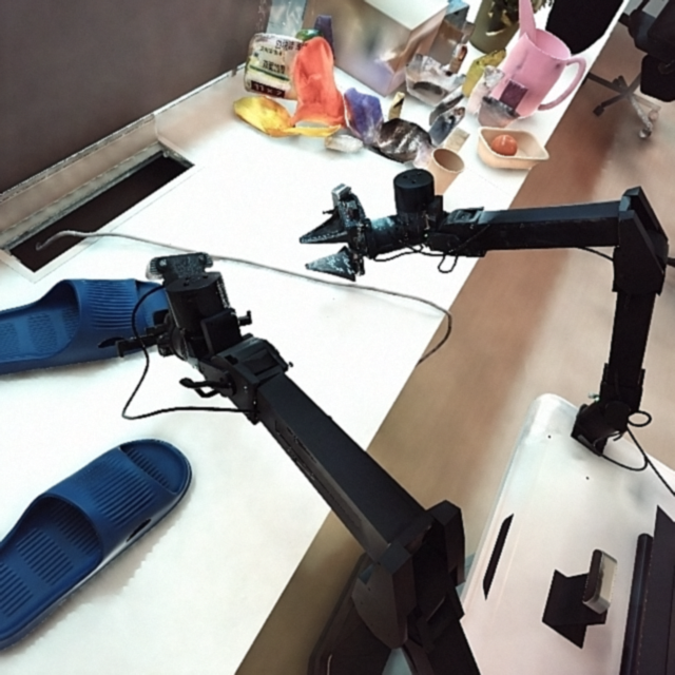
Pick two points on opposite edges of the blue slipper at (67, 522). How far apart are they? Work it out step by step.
Real span: about 10.9 cm
Edge pixels: (42, 493), (104, 567)
Span in the image = sqrt((104 - 42)^2 + (567 - 493)^2) = 97 px
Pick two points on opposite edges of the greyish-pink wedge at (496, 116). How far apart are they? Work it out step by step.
Real span: about 9.0 cm
Edge pixels: (479, 107), (509, 124)
Span in the image = sqrt((509 - 479)^2 + (124 - 107)^2) = 34 px
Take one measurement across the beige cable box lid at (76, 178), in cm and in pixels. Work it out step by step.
Real span: about 6.7 cm
Edge pixels: (65, 160), (86, 194)
Span in the image = sqrt((86 - 65)^2 + (194 - 160)^2) = 40 px
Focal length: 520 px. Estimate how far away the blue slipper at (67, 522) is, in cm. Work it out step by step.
Distance = focal length * real span / span in the image = 520 * 10.9 / 97 = 58.4 cm
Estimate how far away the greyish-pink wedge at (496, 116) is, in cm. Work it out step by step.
Distance = focal length * real span / span in the image = 520 * 9.0 / 34 = 137.6 cm
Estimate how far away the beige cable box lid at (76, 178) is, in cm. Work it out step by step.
Distance = focal length * real span / span in the image = 520 * 6.7 / 40 = 87.1 cm
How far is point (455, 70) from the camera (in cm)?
140.8
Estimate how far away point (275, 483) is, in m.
0.728
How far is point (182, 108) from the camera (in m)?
1.096
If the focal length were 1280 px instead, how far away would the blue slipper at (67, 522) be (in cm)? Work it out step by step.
Distance = focal length * real span / span in the image = 1280 * 10.9 / 97 = 143.8 cm
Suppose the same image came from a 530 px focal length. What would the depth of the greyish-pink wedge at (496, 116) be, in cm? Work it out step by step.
Distance = focal length * real span / span in the image = 530 * 9.0 / 34 = 140.3 cm
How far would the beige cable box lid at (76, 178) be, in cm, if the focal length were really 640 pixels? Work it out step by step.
Distance = focal length * real span / span in the image = 640 * 6.7 / 40 = 107.2 cm
